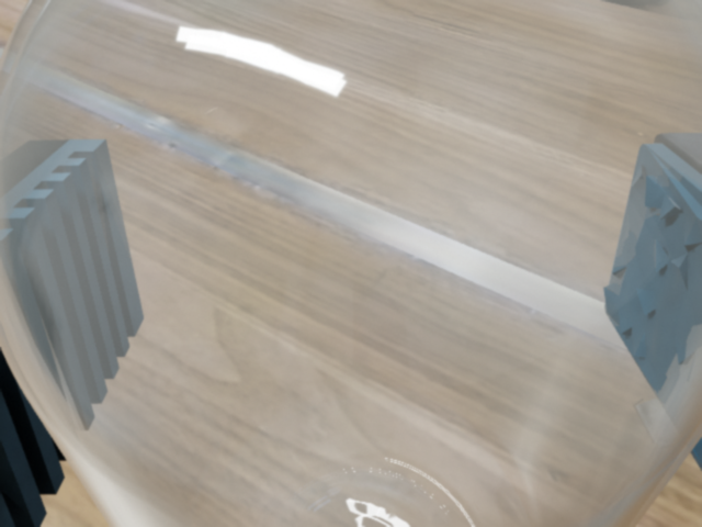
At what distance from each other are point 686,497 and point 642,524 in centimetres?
1.9

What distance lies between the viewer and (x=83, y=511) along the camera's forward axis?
21.8 cm

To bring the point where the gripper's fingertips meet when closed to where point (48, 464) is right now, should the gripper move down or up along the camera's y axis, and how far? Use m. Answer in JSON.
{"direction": "down", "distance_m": 0.021}

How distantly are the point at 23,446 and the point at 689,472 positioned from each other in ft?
0.73

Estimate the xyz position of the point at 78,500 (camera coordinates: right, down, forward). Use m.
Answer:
(-0.095, 0.082, 0.221)

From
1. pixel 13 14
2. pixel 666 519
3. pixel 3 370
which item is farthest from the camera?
pixel 13 14

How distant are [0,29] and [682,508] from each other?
51.0cm

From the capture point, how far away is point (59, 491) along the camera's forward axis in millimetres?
223

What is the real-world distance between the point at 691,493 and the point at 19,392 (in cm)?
22.2

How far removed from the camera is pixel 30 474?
53 mm

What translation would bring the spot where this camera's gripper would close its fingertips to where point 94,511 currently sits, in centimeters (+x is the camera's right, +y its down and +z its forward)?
(-9.0, 8.8, 14.2)

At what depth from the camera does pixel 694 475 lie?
0.703 ft

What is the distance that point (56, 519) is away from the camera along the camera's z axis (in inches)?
8.52

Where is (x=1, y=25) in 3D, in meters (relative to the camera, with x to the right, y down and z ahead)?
(-0.256, -0.174, 0.465)

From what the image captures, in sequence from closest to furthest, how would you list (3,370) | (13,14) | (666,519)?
1. (3,370)
2. (666,519)
3. (13,14)

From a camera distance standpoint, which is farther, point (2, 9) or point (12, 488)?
point (2, 9)

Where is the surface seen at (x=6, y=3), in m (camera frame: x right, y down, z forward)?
(-0.266, -0.200, 0.490)

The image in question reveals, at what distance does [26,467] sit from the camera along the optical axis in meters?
0.05

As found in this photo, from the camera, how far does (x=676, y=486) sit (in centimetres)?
21.2

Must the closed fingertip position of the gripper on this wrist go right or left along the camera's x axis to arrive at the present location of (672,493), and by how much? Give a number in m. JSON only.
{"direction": "right", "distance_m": 0.105}

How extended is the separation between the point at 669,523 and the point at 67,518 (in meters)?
0.20

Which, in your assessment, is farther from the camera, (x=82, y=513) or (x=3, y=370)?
(x=82, y=513)

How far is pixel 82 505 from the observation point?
21.9 cm

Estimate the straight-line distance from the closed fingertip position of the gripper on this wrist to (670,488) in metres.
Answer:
0.19

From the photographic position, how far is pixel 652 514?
0.21 m

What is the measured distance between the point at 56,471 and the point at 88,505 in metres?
0.18

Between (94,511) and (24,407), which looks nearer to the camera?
(24,407)
